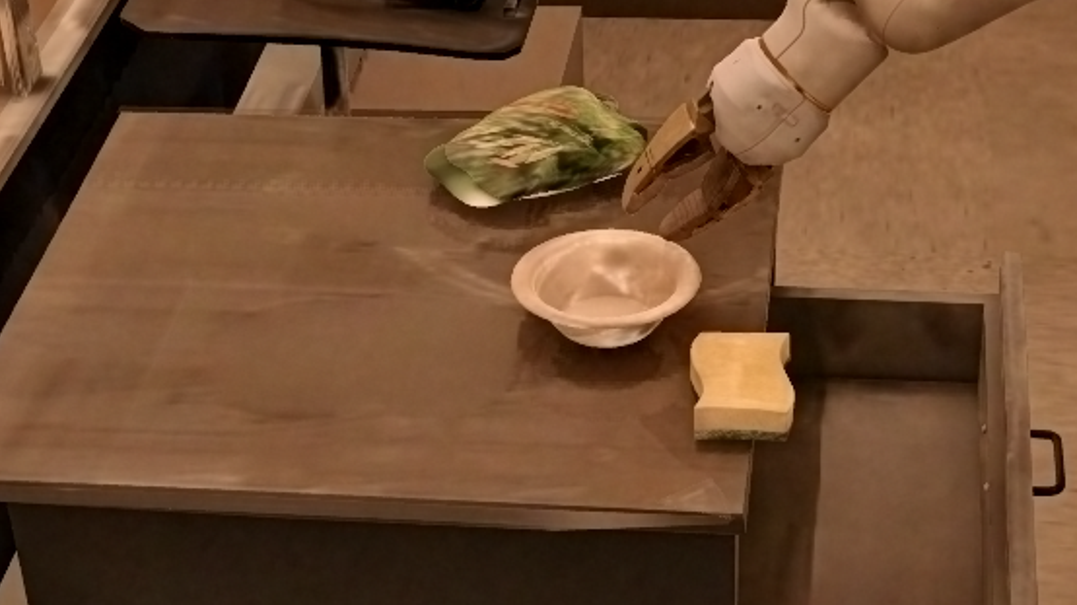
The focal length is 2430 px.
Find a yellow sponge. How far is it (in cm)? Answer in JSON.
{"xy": [720, 378], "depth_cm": 184.4}
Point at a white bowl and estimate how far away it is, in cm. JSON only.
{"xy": [611, 302], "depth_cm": 199.4}
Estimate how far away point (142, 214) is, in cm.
215.4
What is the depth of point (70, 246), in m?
2.12
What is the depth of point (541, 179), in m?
2.10
